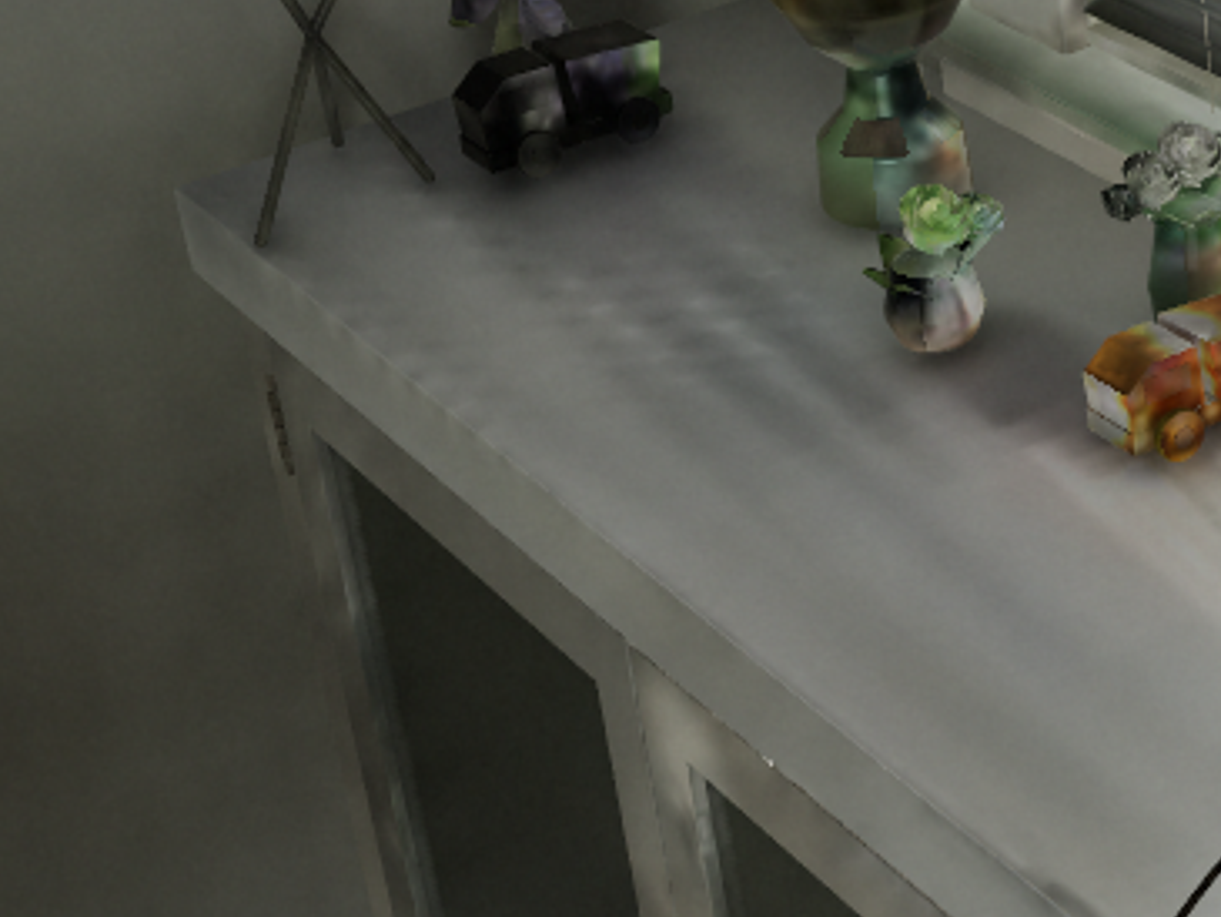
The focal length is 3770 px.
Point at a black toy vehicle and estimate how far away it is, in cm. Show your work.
Location: (510, 118)
Edge pixels: (458, 136), (658, 67)
Span in the image = sqrt((658 - 458)^2 + (136 - 67)^2) = 212 px
Actual span ≈ 13.7 cm
Distance from the camera = focal length * actual span / span in the image = 3770 * 13.7 / 212 = 243.6 cm
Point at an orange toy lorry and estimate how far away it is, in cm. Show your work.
Location: (1202, 339)
Edge pixels: (1166, 311), (1214, 423)
Span in the image = sqrt((1214 - 1166)^2 + (423 - 311)^2) = 122 px
Actual span ≈ 6.7 cm
Distance from the camera = focal length * actual span / span in the image = 3770 * 6.7 / 122 = 207.0 cm
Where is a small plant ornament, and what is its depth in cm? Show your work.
Location: (945, 249)
Edge pixels: (910, 350), (946, 191)
Span in the image = sqrt((946 - 910)^2 + (350 - 191)^2) = 163 px
Actual span ≈ 9.4 cm
Distance from the camera = focal length * actual span / span in the image = 3770 * 9.4 / 163 = 217.4 cm
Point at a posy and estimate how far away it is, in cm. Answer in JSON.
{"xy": [1182, 172], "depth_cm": 208.5}
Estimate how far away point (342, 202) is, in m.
2.44
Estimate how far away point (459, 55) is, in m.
2.58
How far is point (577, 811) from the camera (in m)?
2.31
